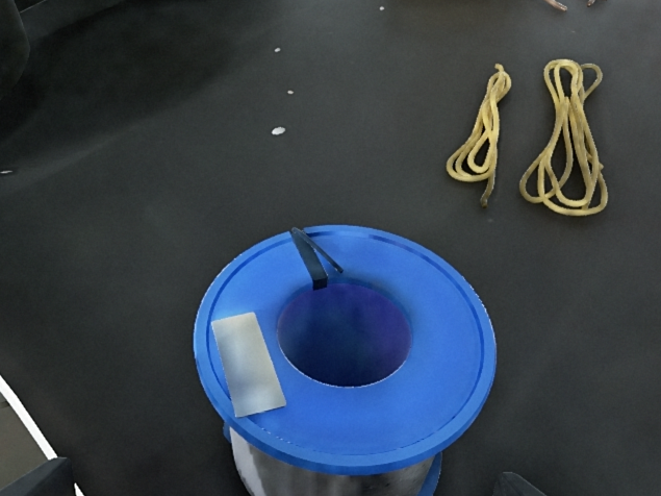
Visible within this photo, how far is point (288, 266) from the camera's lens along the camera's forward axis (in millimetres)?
105

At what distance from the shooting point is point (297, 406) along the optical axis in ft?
0.278

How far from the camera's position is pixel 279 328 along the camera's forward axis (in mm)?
100

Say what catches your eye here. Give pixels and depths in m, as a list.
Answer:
- yellow cord bundles (577, 119): 0.213 m
- blue solder spool (331, 396): 0.086 m

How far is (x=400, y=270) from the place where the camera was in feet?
0.346

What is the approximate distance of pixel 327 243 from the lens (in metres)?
0.109

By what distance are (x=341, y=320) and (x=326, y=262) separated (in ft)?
0.044

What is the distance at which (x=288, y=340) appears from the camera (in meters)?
0.108

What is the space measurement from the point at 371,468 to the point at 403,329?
29mm

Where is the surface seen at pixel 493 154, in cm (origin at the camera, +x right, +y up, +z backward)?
(5.3, 3.0, -19.5)

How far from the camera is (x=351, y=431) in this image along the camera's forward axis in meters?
0.082

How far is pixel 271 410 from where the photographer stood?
3.28 inches

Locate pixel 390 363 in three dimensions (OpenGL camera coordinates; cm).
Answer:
(1.1, -2.2, -11.1)
